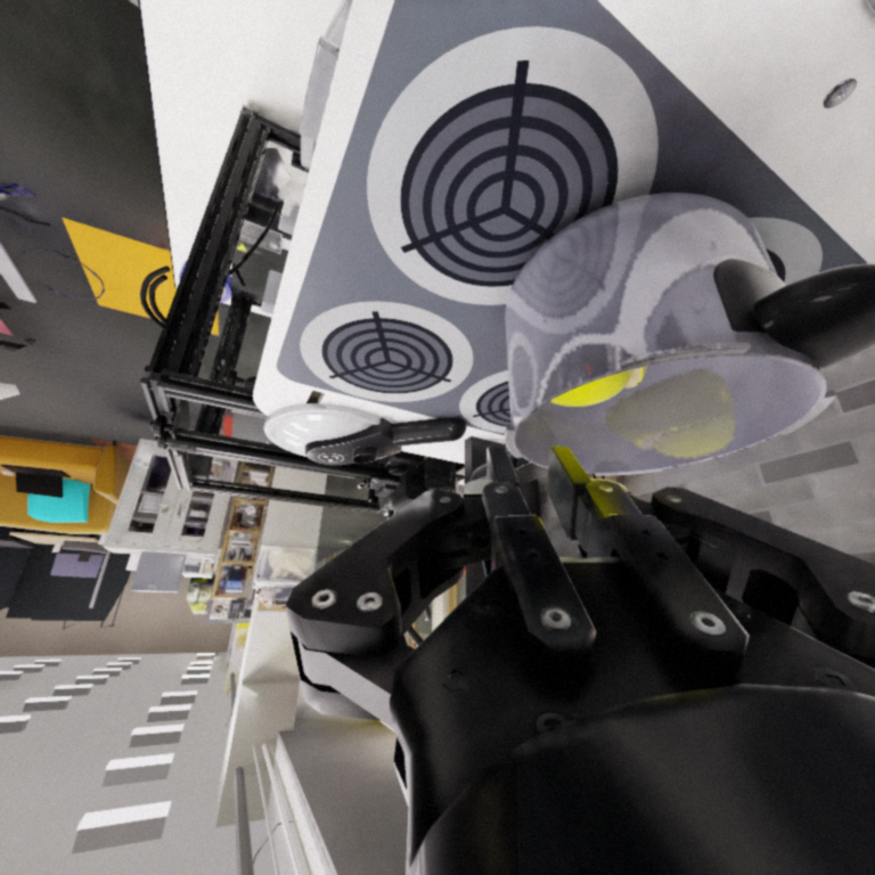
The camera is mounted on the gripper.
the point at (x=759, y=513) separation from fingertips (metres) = 0.176
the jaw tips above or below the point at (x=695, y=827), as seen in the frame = above
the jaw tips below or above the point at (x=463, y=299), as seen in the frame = below
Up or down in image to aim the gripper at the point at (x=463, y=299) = up
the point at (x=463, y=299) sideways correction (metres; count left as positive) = 0.027
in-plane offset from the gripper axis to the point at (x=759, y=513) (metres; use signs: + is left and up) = (-0.155, -0.056)
